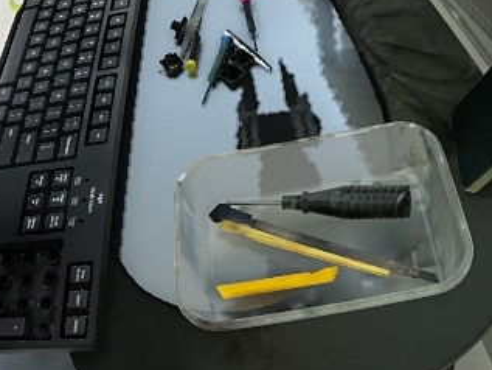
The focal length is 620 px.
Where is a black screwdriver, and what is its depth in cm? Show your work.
Position in the image: (334, 198)
Endpoints: (223, 202), (411, 202)
Span in the image = 411 − 223 = 188 px
True span ≈ 12.3 cm
Depth = focal length × true span / span in the image = 620 × 12.3 / 188 = 40.6 cm
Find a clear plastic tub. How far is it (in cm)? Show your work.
Position in the image: (211, 257)
Endpoints: (173, 252), (459, 200)
Span in the image = √((459 − 173)² + (252 − 200)²) = 291 px
True span ≈ 17.3 cm
Depth = focal length × true span / span in the image = 620 × 17.3 / 291 = 36.9 cm
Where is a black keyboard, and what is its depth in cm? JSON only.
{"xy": [22, 204], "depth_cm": 43.2}
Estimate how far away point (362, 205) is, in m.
0.381
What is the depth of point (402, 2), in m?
0.526
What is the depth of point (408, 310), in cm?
35.7
